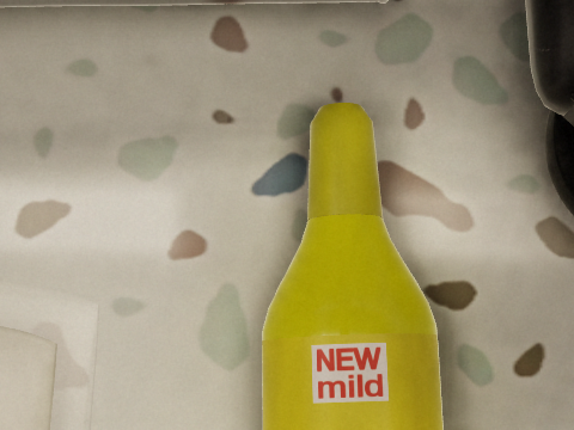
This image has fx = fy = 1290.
> How far is it from the surface at (30,344) over to the surface at (408,238) in inches? Digits only.
3.8
> How far is it from the surface at (249,169) over to the surface at (54,286) in inches? Digits only.
2.3
> How far is it from the surface at (153,100) over to the surface at (176,270) in inches? Digits only.
1.7
> Let me know the depth of the surface at (408,238). Report lengths in inches. Digits only.
12.7
> Estimate the distance from the camera to the surface at (249,169). Report lengths in inches. Digits only.
12.9
